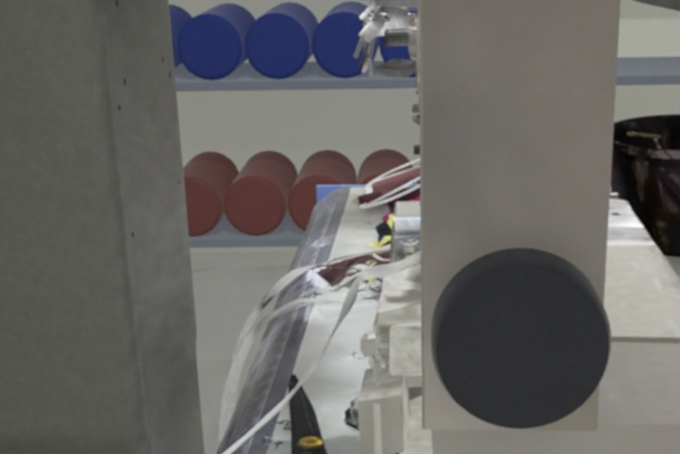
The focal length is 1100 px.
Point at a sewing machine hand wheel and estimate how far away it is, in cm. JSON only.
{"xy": [501, 312], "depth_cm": 44.9}
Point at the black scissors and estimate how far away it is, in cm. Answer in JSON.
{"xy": [310, 441], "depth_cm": 68.4}
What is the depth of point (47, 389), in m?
0.673
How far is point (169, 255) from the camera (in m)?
0.761
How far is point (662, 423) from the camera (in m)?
0.507
